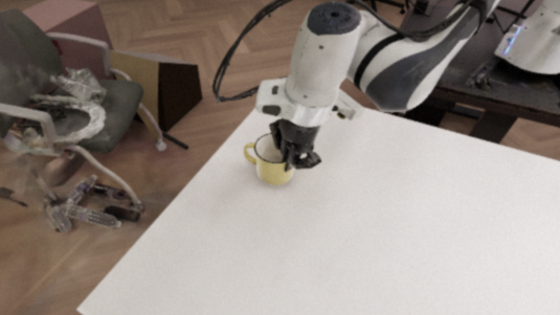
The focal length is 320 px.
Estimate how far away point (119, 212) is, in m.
1.520
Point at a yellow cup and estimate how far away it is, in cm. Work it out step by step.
Position in the image: (263, 150)
Endpoints: (255, 142), (283, 183)
Apparent size = sqrt((283 - 255)^2 + (183 - 142)^2) = 50 px
Real size: about 11.3 cm
Depth = focal length * real size / apparent size = 320 * 11.3 / 50 = 72.3 cm
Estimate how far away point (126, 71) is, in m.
1.719
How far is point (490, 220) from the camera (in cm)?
66.2
